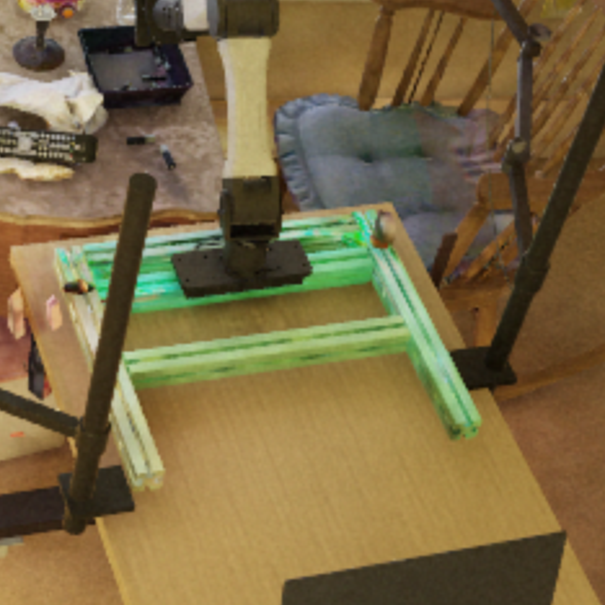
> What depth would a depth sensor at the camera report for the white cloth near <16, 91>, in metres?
3.22
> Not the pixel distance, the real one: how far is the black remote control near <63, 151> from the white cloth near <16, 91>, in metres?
0.15
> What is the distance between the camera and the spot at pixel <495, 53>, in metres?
3.57
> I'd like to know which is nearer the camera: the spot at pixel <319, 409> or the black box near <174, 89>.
spot at pixel <319, 409>
